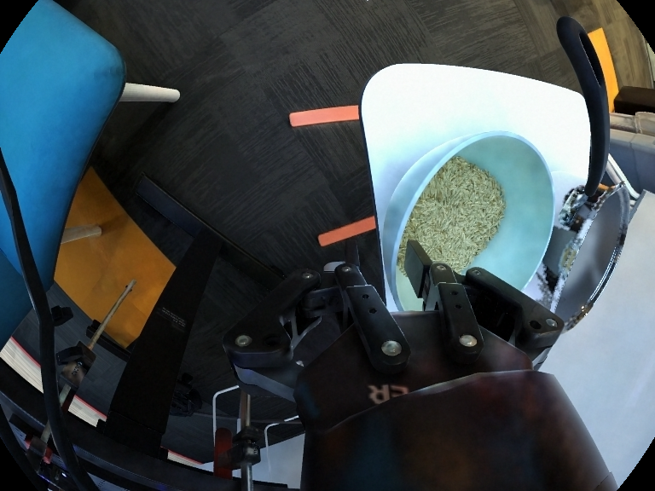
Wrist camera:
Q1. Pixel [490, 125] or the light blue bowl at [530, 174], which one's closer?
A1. The light blue bowl at [530, 174]

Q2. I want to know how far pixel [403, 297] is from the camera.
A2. 18.0 cm

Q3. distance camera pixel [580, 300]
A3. 21.6 cm

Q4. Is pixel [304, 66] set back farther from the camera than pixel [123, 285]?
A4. No

